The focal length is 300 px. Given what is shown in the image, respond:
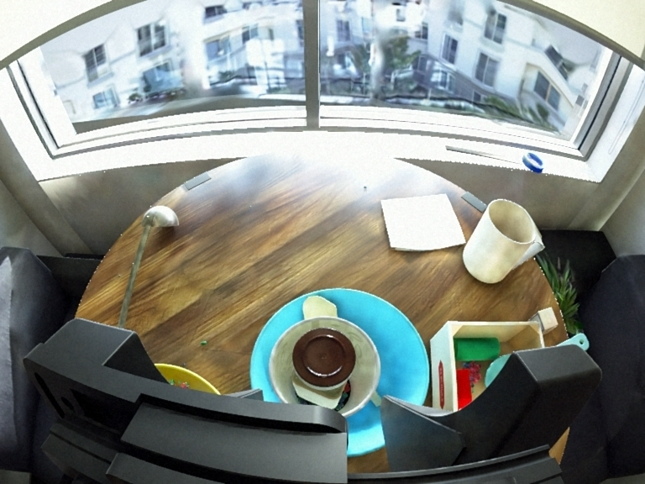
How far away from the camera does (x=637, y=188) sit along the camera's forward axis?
0.86 metres

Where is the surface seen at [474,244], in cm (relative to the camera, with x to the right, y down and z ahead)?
(21.3, 0.4, 38.9)

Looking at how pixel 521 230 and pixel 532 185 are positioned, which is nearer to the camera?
pixel 521 230

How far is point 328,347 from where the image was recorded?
0.20 m

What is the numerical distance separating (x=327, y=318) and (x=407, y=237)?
0.817 feet

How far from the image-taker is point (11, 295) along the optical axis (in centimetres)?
71.7

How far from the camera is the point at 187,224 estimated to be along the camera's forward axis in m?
0.47

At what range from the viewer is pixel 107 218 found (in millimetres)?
1139

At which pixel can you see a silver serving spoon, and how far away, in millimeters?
(165,216), 420 millimeters

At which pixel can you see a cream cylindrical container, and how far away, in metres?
[516, 234], 0.387 metres

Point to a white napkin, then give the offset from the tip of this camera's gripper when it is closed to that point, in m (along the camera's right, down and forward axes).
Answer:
(421, 213), offset (0.165, -0.131, 0.343)

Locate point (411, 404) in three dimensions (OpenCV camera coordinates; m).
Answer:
(0.036, 0.066, 0.107)

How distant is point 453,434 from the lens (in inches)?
2.41

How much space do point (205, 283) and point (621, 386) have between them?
1480 millimetres

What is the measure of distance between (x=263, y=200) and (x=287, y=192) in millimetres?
45

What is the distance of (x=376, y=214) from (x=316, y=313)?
225 mm

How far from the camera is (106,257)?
42.7 centimetres

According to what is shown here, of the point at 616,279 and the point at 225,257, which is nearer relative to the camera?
the point at 225,257

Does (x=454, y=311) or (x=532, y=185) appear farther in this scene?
(x=532, y=185)

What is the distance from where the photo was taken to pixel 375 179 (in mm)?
543
